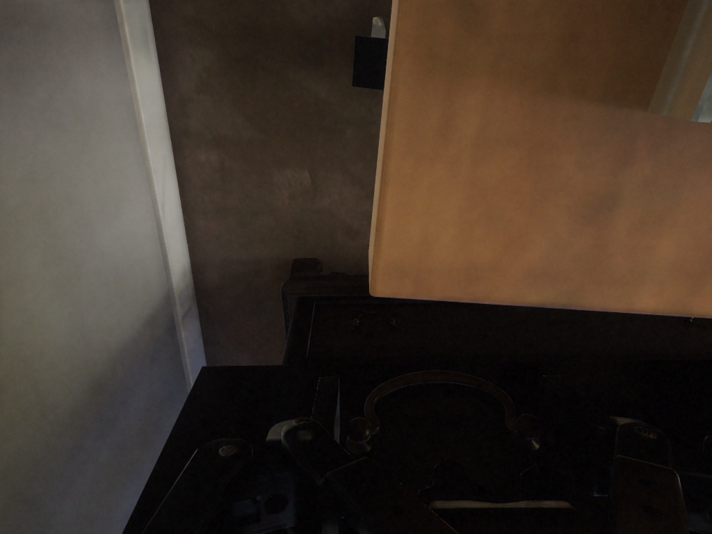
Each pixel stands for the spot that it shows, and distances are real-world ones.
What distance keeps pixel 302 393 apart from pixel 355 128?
0.676m

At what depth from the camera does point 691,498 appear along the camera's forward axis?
10.6cm

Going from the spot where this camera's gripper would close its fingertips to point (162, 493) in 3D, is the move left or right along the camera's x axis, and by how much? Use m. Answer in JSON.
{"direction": "left", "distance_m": 0.095}

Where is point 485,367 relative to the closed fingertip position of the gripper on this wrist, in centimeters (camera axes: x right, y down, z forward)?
(3.0, -0.2, 3.2)

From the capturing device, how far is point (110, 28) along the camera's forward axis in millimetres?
616

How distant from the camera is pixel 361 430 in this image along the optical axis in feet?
0.494

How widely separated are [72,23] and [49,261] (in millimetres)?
301

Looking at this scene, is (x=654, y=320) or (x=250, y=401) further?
(x=654, y=320)

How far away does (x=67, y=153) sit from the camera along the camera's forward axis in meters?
0.530

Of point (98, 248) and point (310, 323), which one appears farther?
point (310, 323)

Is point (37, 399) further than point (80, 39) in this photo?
No

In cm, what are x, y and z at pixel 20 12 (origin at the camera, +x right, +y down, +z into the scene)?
(-35.6, -27.0, 45.0)

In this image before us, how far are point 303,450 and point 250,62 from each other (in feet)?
2.509

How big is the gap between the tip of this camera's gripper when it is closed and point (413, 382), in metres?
0.009

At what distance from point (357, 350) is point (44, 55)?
54.7 cm

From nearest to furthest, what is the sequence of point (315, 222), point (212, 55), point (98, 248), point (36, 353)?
1. point (36, 353)
2. point (98, 248)
3. point (212, 55)
4. point (315, 222)

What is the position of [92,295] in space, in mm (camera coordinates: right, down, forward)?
(-368, 40, 592)

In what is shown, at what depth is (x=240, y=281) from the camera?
3.040ft

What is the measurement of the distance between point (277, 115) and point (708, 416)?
2.448 ft

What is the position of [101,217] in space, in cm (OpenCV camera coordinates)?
(-36.5, -7.1, 60.8)

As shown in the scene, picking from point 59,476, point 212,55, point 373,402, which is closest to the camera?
point 373,402

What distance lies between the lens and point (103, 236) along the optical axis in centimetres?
61.3

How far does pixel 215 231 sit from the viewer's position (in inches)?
34.39

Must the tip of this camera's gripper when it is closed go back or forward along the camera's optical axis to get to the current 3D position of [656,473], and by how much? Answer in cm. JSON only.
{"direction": "back", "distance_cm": 7.7}

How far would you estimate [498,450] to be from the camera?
0.505ft

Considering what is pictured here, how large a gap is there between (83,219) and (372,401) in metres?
0.559

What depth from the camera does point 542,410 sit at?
15.3 cm
